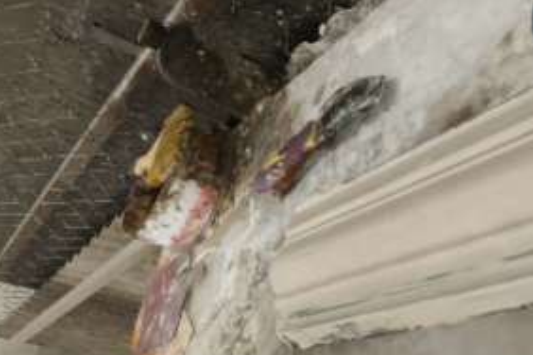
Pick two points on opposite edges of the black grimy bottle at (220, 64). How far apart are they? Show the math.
True span ≈ 7.5 cm
Edges: (201, 98), (233, 43)
Apparent span = √((233 - 201)² + (98 - 43)²) = 64 px
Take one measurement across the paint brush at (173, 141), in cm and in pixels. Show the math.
True span ≈ 9.6 cm
Edges: (145, 179), (194, 113)
Apparent span = √((194 - 145)² + (179 - 113)²) = 82 px
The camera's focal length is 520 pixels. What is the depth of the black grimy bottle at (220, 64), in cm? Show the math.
Distance from the camera = focal length · true span / apparent span = 520 · 7.5 / 64 = 60.9 cm
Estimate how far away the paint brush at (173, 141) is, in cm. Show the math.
Distance from the camera = focal length · true span / apparent span = 520 · 9.6 / 82 = 60.9 cm
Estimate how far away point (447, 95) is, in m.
0.352
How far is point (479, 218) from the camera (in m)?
0.259
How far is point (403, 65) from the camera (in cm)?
41.0
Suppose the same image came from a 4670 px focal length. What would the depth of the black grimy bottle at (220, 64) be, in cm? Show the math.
Distance from the camera = focal length · true span / apparent span = 4670 · 7.5 / 64 = 547.3 cm
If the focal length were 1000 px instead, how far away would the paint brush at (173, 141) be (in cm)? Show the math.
Distance from the camera = focal length · true span / apparent span = 1000 · 9.6 / 82 = 117.1 cm
